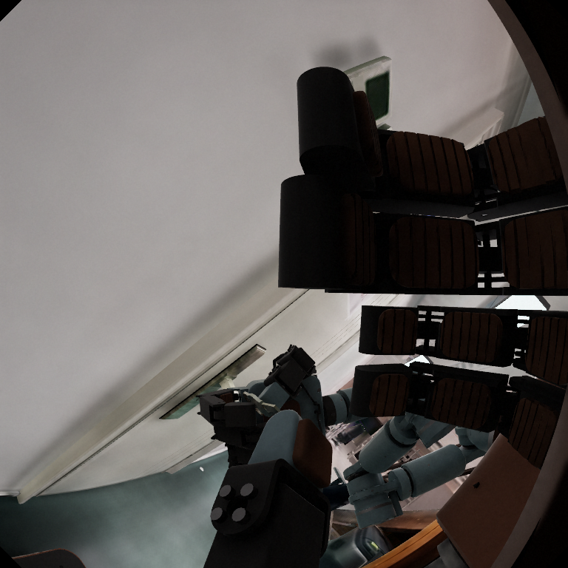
<question>Estimate the distance that separates the spot at (94,457) and the silver key located at (260,405).</question>
<answer>74.3 cm</answer>
<question>Which lies at the greater depth: the silver key located at (260,405) or the spot at (94,457)?</question>
<answer>the spot at (94,457)</answer>
<question>Looking at this photo, what's the depth of the spot at (379,438)?</question>
<answer>37.1 cm</answer>
<question>Along the viewing direction, how far away is the spot at (271,524)?</question>
<answer>4.1 cm</answer>
<question>Work out how far the spot at (223,381) is from the camera's viewpoint.</question>
<answer>60.8 cm</answer>
